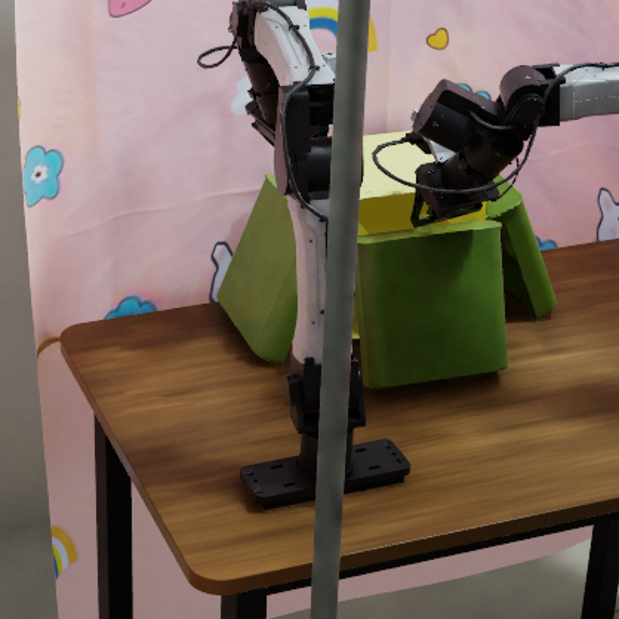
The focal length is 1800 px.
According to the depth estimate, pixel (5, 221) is 3.05 m from the camera.
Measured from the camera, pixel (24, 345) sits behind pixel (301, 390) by 1.06 m.
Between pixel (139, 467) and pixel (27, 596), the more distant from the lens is pixel (27, 596).
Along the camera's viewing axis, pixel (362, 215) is 2.47 m out.
